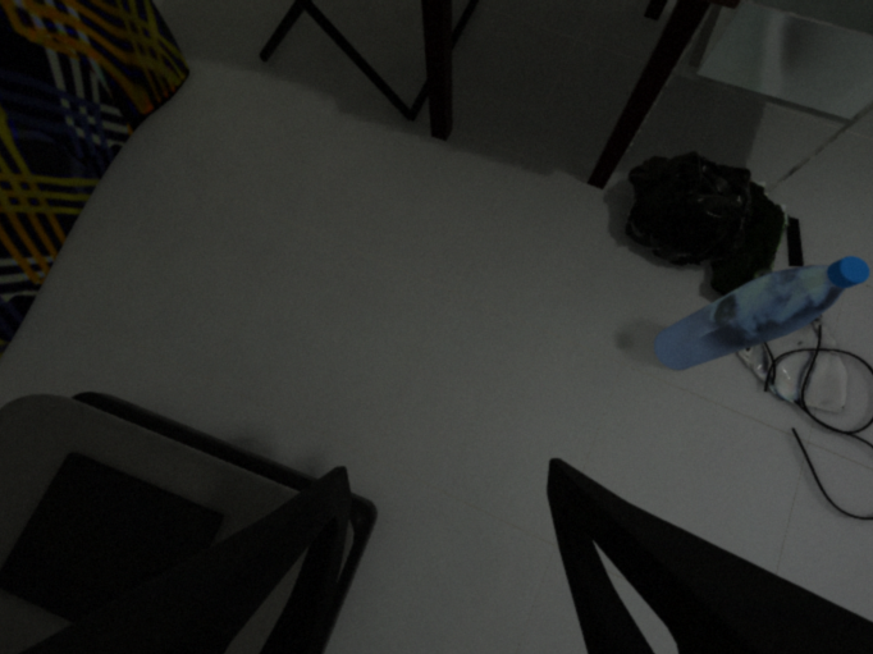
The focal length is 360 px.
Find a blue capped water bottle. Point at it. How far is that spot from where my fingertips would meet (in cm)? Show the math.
Where the fingertips would meet: at (448, 480), depth ≈ 11.4 cm
Blue capped water bottle: at (808, 297), depth ≈ 38.6 cm
Ahead = object depth − fingertip depth = 38.6 − 11.4 = 27.2 cm
Right of the fingertips ≈ 38.4 cm
Down from the fingertips ≈ -11.1 cm
Total distance = √(ahead² + right² + down²) = √(27.2² + 38.4² + (-11.1)²) = 48.3 cm
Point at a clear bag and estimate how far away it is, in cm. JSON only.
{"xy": [799, 370], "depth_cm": 62.8}
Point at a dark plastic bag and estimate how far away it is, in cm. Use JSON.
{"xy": [668, 193], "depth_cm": 58.8}
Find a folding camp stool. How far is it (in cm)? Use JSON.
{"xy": [380, 83], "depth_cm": 69.9}
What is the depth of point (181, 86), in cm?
78.0
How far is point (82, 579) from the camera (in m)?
0.383
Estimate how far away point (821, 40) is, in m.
0.462
